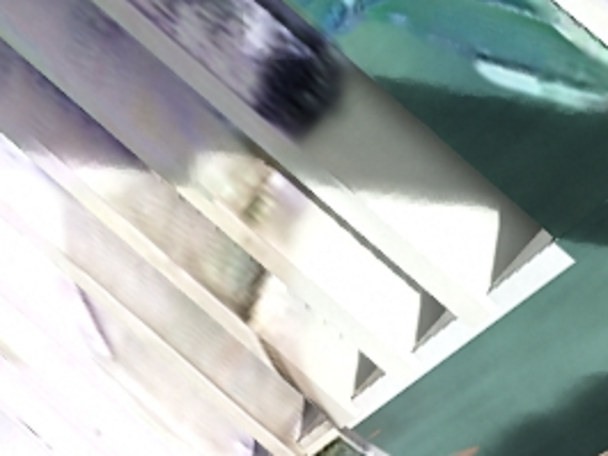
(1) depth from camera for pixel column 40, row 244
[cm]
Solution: Pixel column 40, row 244 sits about 44.5 cm away.
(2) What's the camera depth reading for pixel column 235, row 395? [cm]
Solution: The camera is 44.2 cm from pixel column 235, row 395.
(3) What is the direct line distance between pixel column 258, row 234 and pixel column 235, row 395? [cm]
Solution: Roughly 8.7 cm.
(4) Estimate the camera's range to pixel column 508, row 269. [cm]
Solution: Looks like 34.9 cm.
